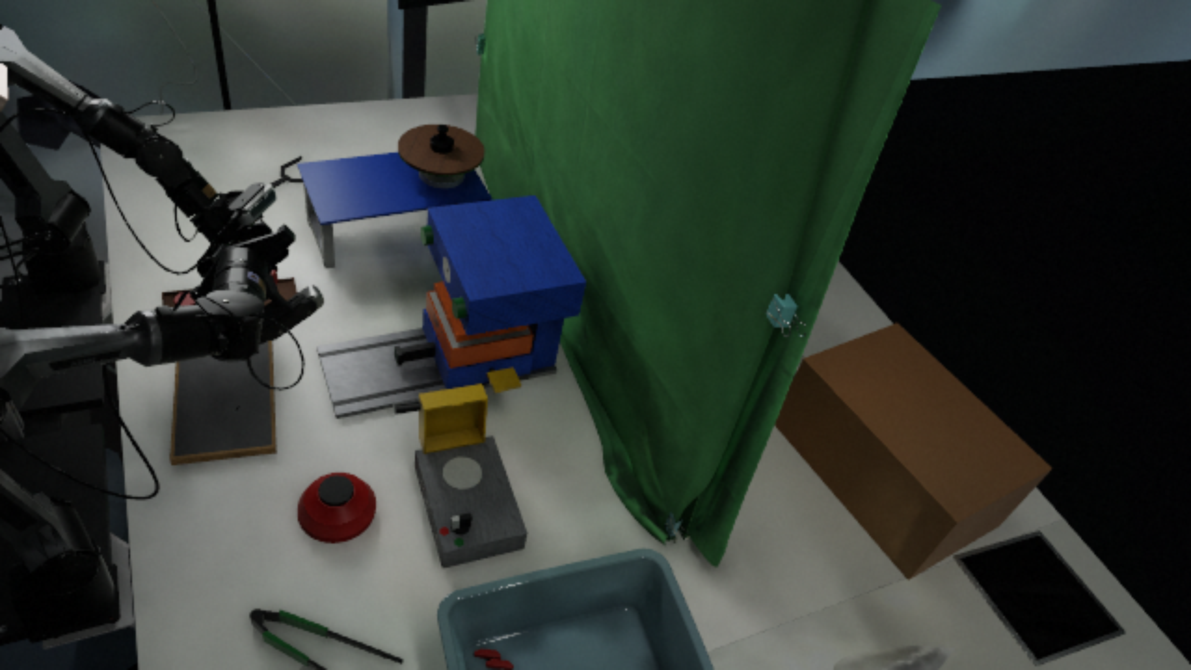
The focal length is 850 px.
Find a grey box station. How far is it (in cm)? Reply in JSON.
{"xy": [456, 505], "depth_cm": 119.1}
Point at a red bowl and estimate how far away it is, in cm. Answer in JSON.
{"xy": [347, 510], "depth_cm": 115.9}
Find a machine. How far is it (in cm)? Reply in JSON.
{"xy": [516, 332], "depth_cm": 136.6}
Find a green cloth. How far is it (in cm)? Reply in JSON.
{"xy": [853, 166], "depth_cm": 82.2}
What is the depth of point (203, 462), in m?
1.220
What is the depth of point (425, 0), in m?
1.779
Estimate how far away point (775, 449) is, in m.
1.417
